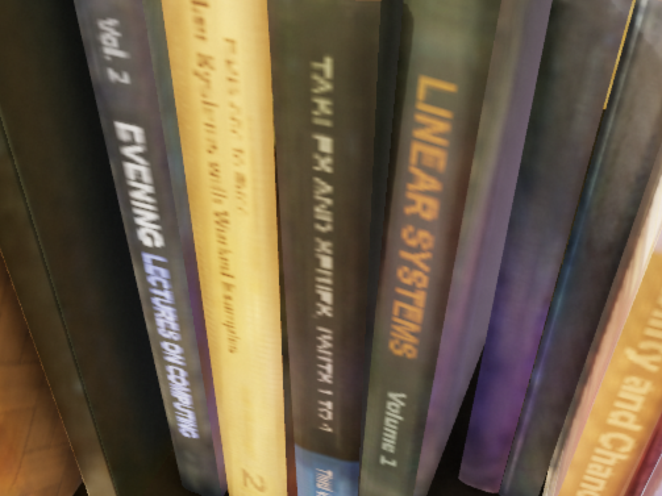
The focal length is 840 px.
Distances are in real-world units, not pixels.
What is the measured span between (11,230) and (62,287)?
23mm

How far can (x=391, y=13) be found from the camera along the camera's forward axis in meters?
0.183

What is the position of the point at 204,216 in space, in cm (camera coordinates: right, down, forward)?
(-3.5, -0.8, 23.7)

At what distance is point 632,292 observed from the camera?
0.207 m

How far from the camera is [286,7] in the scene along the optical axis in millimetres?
181

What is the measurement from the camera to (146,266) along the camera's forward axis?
257 mm

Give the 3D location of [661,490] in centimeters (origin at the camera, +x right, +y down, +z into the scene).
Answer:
(10.1, 7.4, 24.5)

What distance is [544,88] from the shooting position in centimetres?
21.9

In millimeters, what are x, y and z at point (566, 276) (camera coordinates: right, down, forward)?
(73, 10, 256)

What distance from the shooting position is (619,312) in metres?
0.228

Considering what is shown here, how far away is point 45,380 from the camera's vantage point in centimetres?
29.1

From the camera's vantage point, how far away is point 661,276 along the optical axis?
18.8 cm

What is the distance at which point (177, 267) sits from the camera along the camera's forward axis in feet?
0.831
